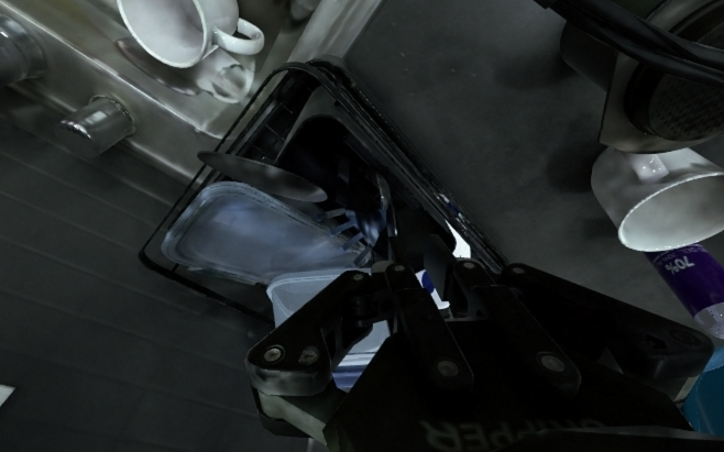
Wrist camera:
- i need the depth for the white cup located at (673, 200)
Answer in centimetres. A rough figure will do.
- Around 31 centimetres.
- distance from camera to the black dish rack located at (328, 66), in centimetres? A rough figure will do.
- 25 centimetres from the camera.
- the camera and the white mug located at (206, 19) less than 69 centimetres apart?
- Yes.
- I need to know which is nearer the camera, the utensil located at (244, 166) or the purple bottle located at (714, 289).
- I'd say the utensil.
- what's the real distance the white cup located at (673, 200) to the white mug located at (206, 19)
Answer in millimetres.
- They're about 516 millimetres apart.
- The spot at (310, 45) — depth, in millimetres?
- 284 millimetres, roughly.
